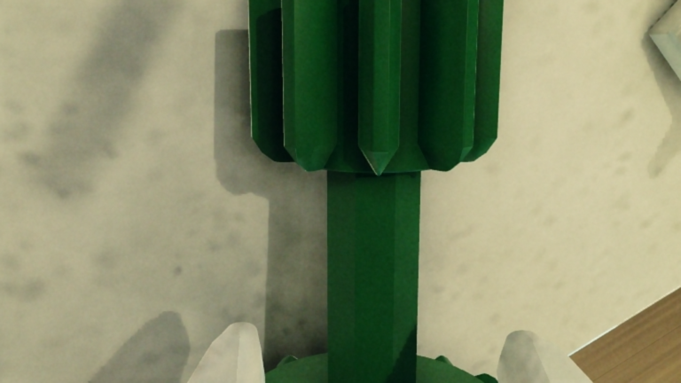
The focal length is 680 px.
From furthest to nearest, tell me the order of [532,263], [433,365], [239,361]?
[532,263], [433,365], [239,361]

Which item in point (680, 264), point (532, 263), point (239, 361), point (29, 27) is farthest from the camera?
point (680, 264)

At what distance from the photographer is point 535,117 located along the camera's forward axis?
16.3 cm

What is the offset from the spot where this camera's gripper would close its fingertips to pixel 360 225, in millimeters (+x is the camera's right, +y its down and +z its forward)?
(-3, -18, 10)

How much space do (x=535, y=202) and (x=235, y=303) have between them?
3.12 inches

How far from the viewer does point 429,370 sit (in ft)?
0.47

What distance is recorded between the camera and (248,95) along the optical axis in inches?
5.19

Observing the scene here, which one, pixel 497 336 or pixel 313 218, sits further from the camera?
pixel 497 336

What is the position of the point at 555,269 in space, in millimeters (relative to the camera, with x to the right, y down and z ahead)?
(58, 21, 182)

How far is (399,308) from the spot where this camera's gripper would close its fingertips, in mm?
15

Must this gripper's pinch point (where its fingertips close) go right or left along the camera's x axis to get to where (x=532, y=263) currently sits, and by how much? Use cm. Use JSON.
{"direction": "right", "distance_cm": 4.4}

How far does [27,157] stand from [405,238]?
6.7 centimetres

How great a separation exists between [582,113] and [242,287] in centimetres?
9.3

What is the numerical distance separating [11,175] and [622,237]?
0.15 metres

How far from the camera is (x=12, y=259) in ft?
0.41

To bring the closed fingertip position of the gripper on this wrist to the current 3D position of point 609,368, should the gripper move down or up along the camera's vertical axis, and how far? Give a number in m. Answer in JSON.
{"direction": "down", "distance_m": 0.393}

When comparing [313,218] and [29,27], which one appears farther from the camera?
[313,218]

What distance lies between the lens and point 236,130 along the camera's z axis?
0.436 feet

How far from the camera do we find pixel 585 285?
0.19 meters

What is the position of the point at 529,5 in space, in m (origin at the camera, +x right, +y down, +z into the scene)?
(0.042, -0.042, 0.152)

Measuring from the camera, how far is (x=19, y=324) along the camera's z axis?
0.13m

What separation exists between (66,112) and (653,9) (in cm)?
13.7

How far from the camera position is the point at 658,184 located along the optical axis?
7.41 inches

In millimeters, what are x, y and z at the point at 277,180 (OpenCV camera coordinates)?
(-13, -2, 140)

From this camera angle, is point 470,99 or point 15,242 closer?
point 470,99

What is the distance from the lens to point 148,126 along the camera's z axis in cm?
12.6
